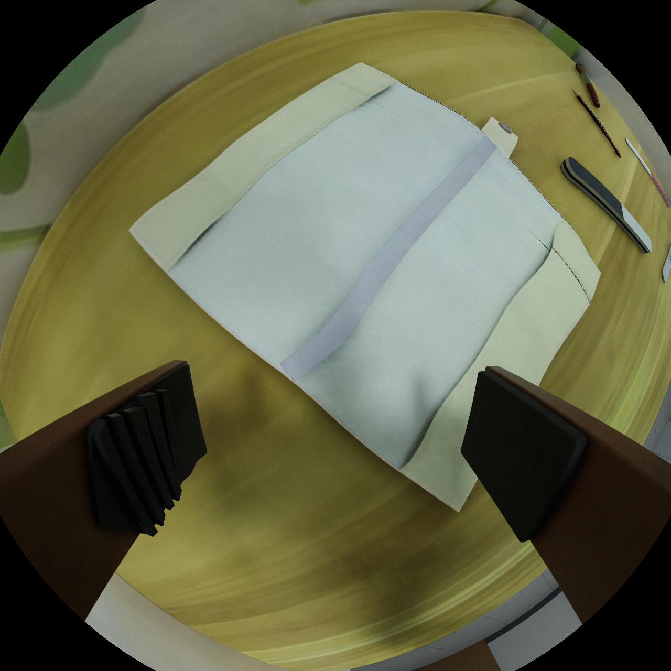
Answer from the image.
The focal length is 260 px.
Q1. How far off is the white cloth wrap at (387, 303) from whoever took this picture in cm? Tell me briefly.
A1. The white cloth wrap at (387, 303) sits about 12.3 centimetres away.

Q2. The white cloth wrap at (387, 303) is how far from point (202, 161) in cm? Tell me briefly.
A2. That's roughly 13.8 centimetres.

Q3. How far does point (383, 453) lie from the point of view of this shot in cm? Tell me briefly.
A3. 11.3 centimetres or so.

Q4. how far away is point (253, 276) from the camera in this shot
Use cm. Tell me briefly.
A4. Looks like 11.3 centimetres.

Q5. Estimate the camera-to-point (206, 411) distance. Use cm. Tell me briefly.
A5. Looks like 12.6 centimetres.

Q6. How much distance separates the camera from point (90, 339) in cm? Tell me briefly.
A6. Looks like 12.1 centimetres.

